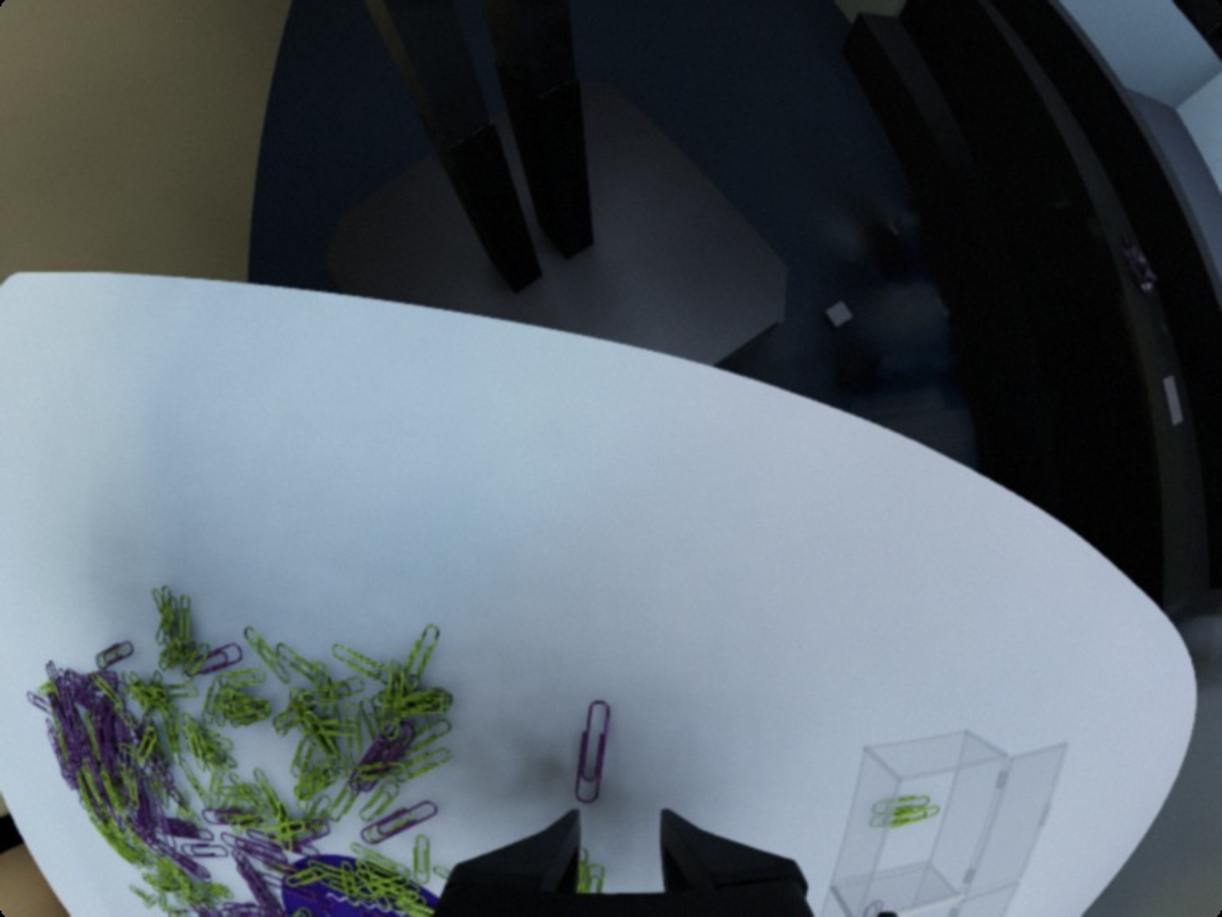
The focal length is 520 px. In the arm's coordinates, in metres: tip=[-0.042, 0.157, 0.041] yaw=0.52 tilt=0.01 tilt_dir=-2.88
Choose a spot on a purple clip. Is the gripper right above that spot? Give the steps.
Purple clip: at (599, 774)
Going straight down, the gripper lands at: (620, 770)
Gap right in the picture ≈ -0.009 m
Gap up in the picture ≈ -0.001 m
Picture right, in the arm's axes = (cos(yaw), sin(yaw)) = (cos(0.52), sin(0.52)) = (0.868, 0.497)
Picture up, in the arm's axes = (-sin(yaw), cos(yaw)) = (-0.497, 0.868)
Move = gap right × picture right + gap up × picture up = -0.009 × (0.868, 0.497) + (-0.001) × (-0.497, 0.868) = (-0.007, -0.005) m
Goal = tip + move = (-0.042, 0.157) + (-0.007, -0.005) = (-0.049, 0.152) m
Length of the move = √((-0.007)² + (-0.005)²) = 0.009 m
Lined up (within 0.02 m)? 0.009 < 0.02, so yes
